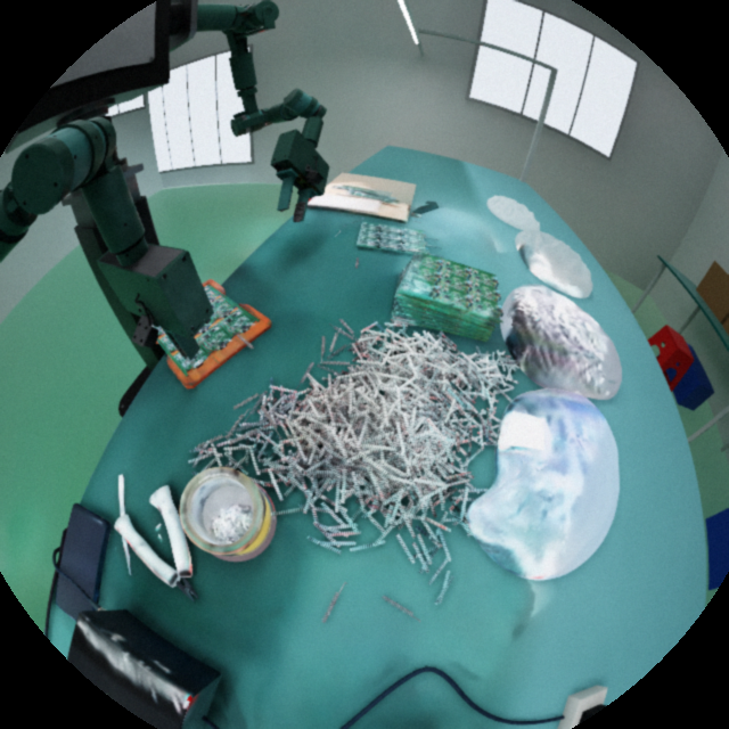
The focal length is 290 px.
The camera sees the yellow cylinder at column 229, row 498 at a depth of 286 mm.
The camera sees the plastic bag at column 558, row 527 at a depth of 277 mm.
Pixel column 588, row 300 is at a depth of 680 mm.
Looking at pixel column 443, row 304 and pixel column 481, row 564, the one further back is pixel column 443, row 304.
The camera sees pixel column 137, row 594 at a depth of 189 mm.
As far as I can tell, pixel column 519, row 559 is 255 mm from the camera.
